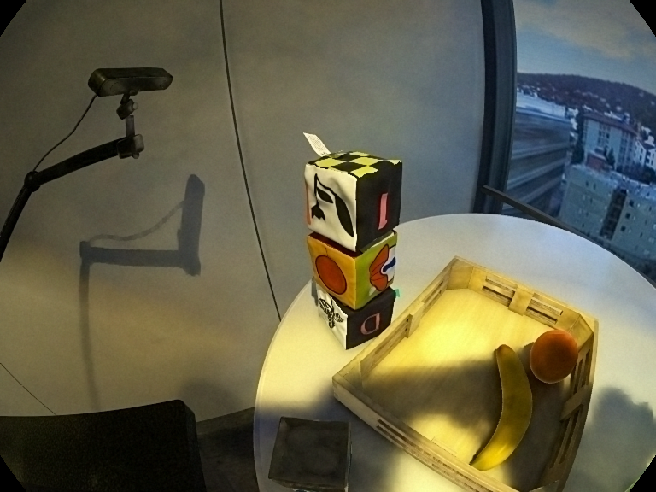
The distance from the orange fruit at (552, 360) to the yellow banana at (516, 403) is 2.9 inches.
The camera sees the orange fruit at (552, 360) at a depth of 8.7 inches.
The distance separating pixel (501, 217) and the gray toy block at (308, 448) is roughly 28.6 inches.
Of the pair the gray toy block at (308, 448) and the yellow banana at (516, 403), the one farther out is the yellow banana.
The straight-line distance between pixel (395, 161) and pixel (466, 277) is 10.5 inches.
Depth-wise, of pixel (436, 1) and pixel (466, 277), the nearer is pixel (466, 277).
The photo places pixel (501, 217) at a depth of 25.0 inches.
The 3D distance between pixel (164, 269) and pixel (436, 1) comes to 51.4 inches.
